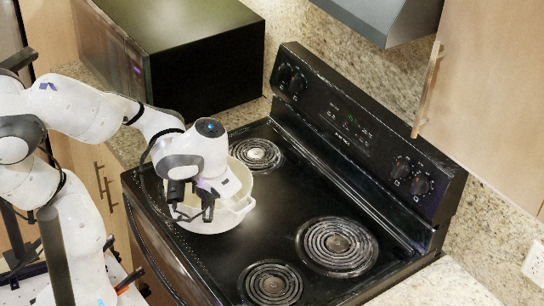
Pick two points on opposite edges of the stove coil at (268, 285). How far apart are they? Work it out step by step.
Real size ≈ 14.8 cm
Edge pixels: (245, 285), (302, 285)
Size in pixels = 302 - 245 = 57 px
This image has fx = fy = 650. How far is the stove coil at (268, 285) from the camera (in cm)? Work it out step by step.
Distance = focal length × real size / size in pixels = 650 × 14.8 / 57 = 168.8 cm
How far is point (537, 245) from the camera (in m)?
1.589
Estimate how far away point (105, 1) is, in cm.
226.3
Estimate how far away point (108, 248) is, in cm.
192.4
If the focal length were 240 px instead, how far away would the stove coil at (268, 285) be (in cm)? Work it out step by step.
Distance = focal length × real size / size in pixels = 240 × 14.8 / 57 = 62.3 cm
